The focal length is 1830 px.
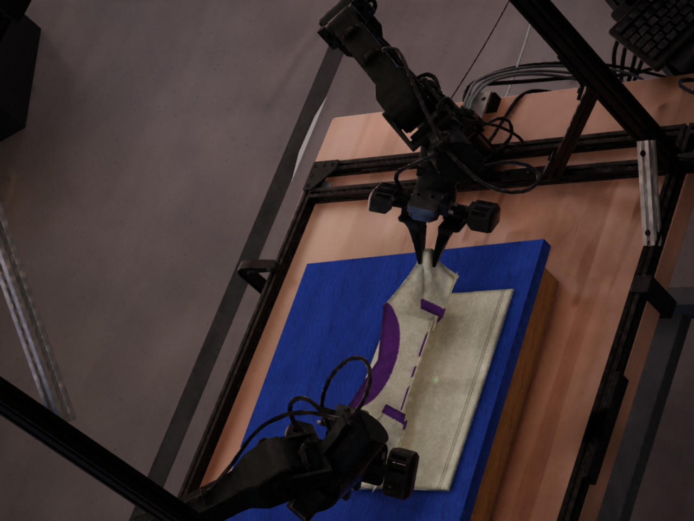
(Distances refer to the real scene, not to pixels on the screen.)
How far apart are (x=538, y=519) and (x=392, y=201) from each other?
47.8cm

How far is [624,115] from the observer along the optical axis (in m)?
2.573

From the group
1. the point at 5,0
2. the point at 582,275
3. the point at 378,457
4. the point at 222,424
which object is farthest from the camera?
the point at 222,424

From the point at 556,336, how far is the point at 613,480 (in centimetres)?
59.9

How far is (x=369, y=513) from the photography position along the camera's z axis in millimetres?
2547

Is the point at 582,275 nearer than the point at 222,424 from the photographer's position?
Yes

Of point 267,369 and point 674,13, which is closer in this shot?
point 674,13

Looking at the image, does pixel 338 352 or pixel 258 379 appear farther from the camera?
pixel 258 379

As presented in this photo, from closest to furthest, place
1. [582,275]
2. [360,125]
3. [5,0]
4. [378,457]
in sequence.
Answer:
[5,0], [378,457], [582,275], [360,125]

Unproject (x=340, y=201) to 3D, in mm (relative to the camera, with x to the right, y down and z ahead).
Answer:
(-12, -101, 3111)

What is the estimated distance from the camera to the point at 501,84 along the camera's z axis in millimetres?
3086

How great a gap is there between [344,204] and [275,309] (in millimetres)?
213

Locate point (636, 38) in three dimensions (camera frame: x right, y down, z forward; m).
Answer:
(0.446, -0.342, 2.828)

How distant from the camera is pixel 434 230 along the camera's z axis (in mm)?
2924

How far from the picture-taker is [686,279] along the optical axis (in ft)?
12.163

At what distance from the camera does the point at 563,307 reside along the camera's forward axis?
8.715ft

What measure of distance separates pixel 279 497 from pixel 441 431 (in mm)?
381

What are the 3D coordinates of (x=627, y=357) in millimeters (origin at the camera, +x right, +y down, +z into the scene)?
(385, 134, 2522)

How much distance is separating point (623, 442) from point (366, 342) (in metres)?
0.652

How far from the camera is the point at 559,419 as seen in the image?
2542 millimetres

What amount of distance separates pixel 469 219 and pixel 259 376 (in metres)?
0.622

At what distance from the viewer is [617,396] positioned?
248.2 cm

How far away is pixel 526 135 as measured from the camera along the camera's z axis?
2915mm
